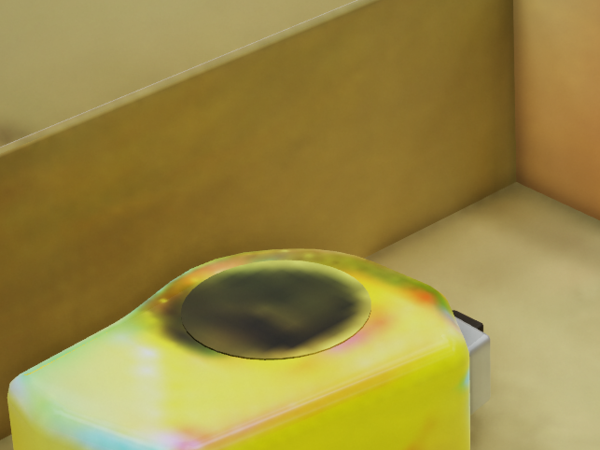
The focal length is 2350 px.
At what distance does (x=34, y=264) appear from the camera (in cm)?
38.9

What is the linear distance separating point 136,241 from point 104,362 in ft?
0.13

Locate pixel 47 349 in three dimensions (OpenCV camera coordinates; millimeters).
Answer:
(-43, 21, 397)

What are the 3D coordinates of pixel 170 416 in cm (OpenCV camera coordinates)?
(-1.9, 2.9, 35.3)

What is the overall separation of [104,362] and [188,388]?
0.02 m

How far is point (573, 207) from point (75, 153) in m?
0.11

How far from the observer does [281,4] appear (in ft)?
1.37

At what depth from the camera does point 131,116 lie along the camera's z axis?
39.2cm

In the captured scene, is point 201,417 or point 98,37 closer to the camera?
point 201,417

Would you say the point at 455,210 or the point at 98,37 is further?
the point at 455,210

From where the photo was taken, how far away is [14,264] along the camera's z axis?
0.39 meters

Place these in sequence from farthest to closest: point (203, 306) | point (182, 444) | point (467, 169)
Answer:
point (467, 169)
point (203, 306)
point (182, 444)

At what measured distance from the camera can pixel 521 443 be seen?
388 mm

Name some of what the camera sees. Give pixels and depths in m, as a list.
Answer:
- yellow tape measure (312, 347): 0.367 m

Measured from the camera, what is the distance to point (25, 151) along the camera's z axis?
38.0cm

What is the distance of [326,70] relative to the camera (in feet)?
1.38

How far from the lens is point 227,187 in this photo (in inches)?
16.25

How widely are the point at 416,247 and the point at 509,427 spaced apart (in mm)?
62
